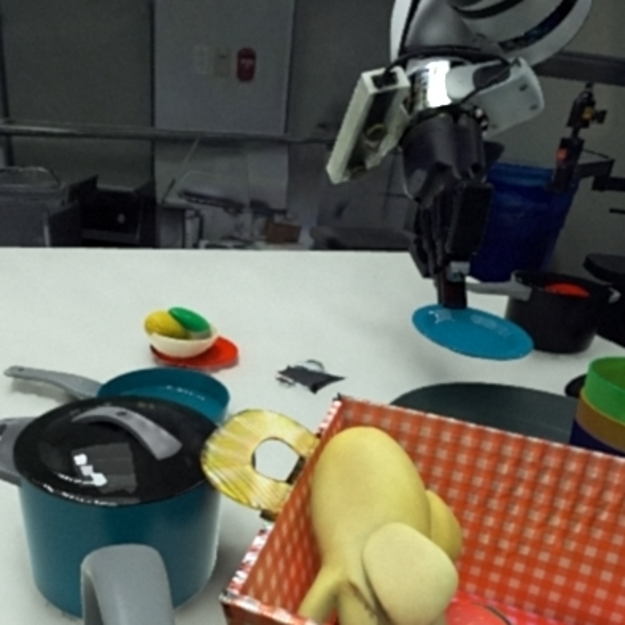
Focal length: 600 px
- Which has more distance from the camera: the spot at pixel x=396, y=522 or the small blue plate near x=457, y=331?
- the small blue plate near x=457, y=331
- Need the camera-distance difference: the spot at pixel x=199, y=546 minus the yellow plush toy near x=380, y=527. Use inches.
- 2.3 in
- Any idea how far the black pot near x=565, y=331 is from the small blue plate near x=457, y=331 in inches?
- 11.5 in
- From the camera, how far is the black pot near x=565, y=331 in inches?
- 29.9 in
